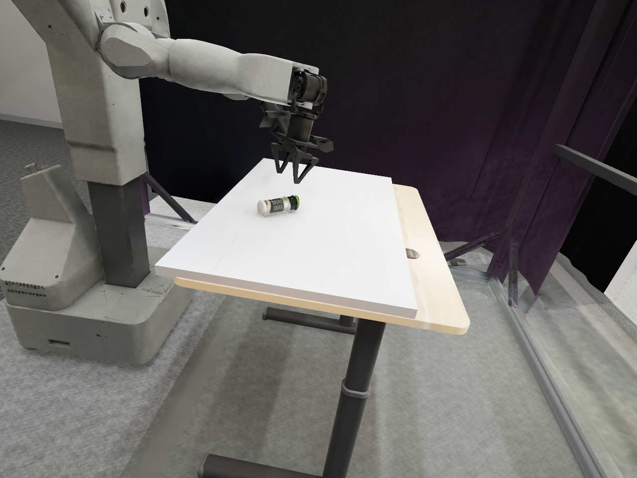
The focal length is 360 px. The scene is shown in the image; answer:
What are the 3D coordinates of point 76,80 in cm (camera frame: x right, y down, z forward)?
(-68.0, -44.5, 100.5)

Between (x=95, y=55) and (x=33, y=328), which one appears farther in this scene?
(x=33, y=328)

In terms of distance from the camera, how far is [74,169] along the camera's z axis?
113.9 cm

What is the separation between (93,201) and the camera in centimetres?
121.1

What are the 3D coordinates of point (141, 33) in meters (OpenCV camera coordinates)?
(-0.400, -0.464, 0.809)

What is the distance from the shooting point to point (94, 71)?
99.0 cm

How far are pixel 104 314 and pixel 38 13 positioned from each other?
0.90 m

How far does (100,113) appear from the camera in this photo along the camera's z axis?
104.2 centimetres

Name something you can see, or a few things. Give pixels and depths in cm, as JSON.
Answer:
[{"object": "spice jar", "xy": [273, 205], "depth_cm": 90.7}]

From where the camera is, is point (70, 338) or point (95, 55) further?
point (70, 338)

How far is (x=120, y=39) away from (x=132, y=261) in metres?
0.79

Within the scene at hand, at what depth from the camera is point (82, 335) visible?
1.24m

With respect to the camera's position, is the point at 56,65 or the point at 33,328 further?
the point at 33,328

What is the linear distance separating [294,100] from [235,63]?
0.15 meters

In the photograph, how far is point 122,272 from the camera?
4.390 feet

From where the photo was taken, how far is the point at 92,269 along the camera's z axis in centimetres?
133.2

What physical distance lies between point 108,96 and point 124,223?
424 mm

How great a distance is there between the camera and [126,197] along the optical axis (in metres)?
1.22
